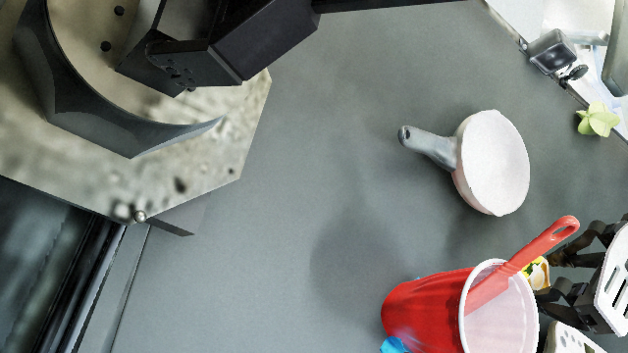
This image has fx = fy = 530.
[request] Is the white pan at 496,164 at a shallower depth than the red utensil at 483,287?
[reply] no
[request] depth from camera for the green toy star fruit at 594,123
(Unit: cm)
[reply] 72.5
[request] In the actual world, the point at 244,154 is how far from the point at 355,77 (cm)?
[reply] 18.4
